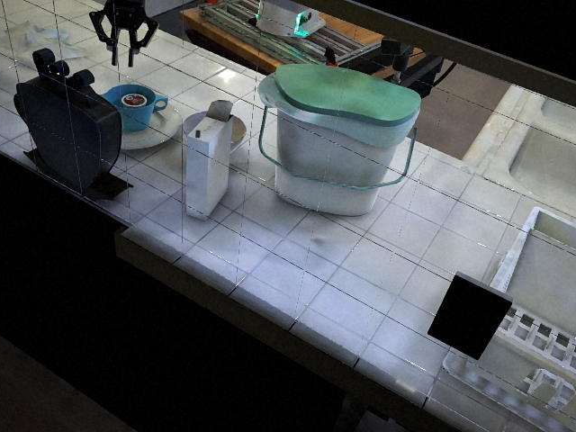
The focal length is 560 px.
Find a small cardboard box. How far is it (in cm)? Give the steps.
Location: (202, 195)
Edges: (202, 219), (212, 101)
Size in the image = sqrt((212 - 202)**2 + (219 - 101)**2) = 118 px
Physical size ~ 20.7 cm
Depth = focal length * physical size / size in the image = 560 * 20.7 / 118 = 98.2 cm
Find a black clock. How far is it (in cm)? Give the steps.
Location: (58, 161)
Edges: (58, 61), (84, 196)
Size in the image = sqrt((84 - 58)**2 + (196 - 61)**2) = 137 px
Physical size ~ 23.8 cm
Depth = focal length * physical size / size in the image = 560 * 23.8 / 137 = 97.3 cm
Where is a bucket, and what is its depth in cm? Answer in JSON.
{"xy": [381, 108], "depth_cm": 92.5}
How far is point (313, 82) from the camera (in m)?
0.97
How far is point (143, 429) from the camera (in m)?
1.52
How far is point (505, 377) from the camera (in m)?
0.77
